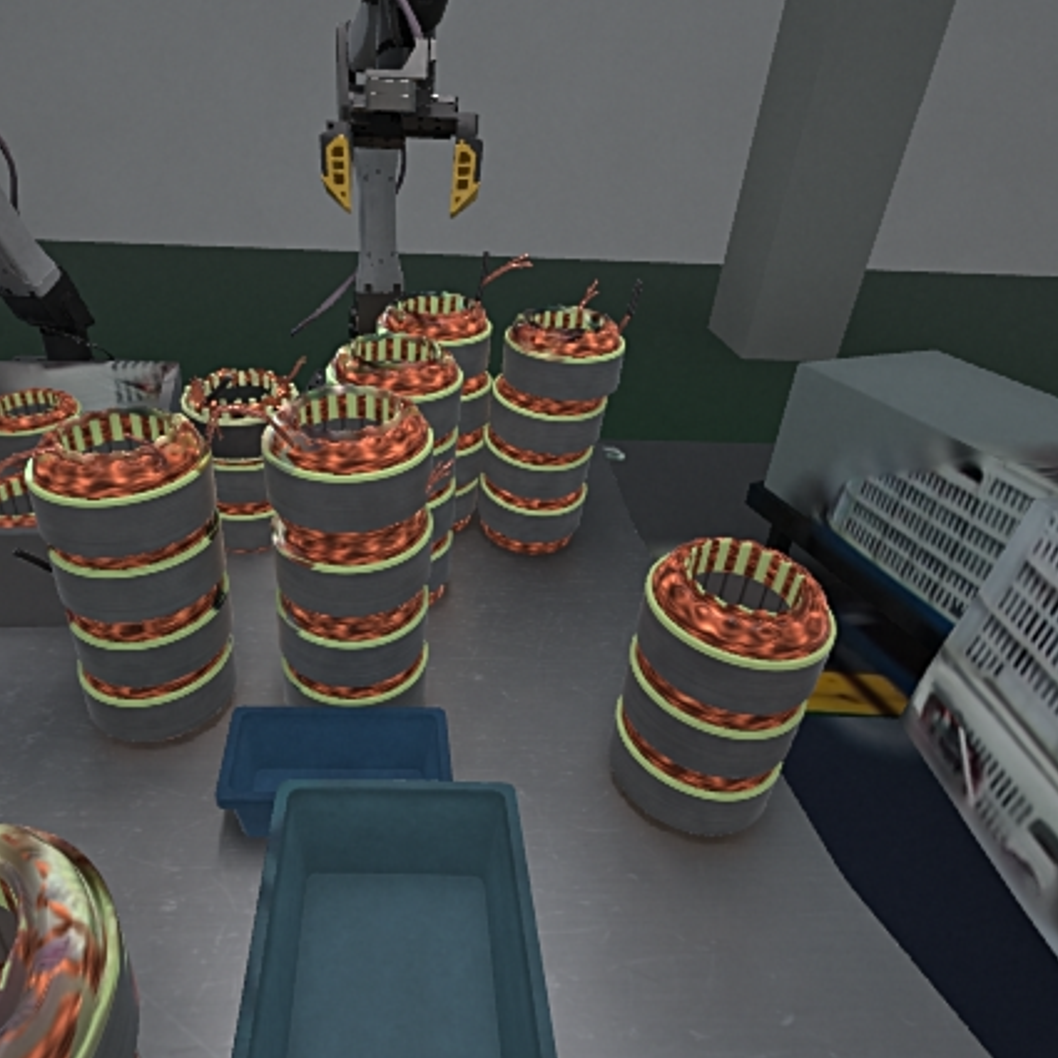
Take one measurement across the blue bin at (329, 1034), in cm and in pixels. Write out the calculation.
Real size: about 14.0 cm
Edge pixels: (244, 975), (545, 979)
Apparent size = sqrt((545 - 244)^2 + (979 - 975)^2) = 301 px
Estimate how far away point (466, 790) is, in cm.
42.9
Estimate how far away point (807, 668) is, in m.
0.416
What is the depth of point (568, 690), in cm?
60.4
